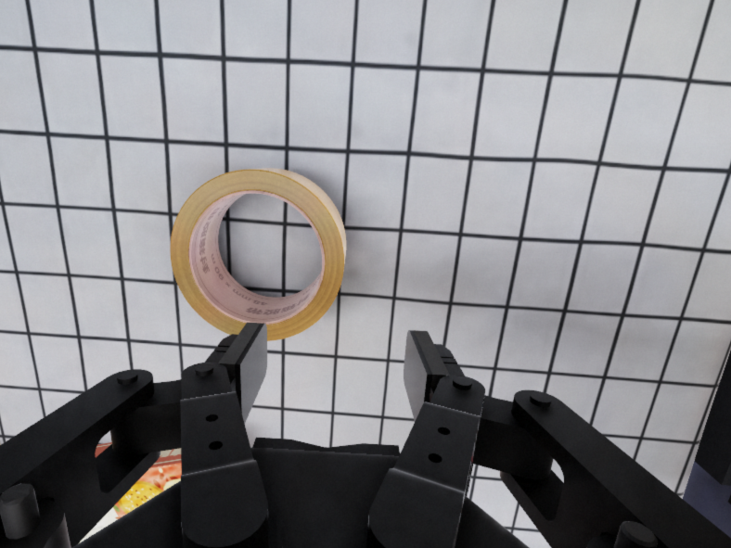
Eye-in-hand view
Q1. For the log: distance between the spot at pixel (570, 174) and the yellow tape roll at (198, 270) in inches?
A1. 9.1 inches.

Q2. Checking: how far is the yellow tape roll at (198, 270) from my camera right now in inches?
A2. 9.1 inches.

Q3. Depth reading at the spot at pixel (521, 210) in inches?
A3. 10.6 inches.

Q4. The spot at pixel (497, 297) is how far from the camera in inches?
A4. 11.1 inches.

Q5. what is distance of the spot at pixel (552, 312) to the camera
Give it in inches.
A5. 11.3 inches.

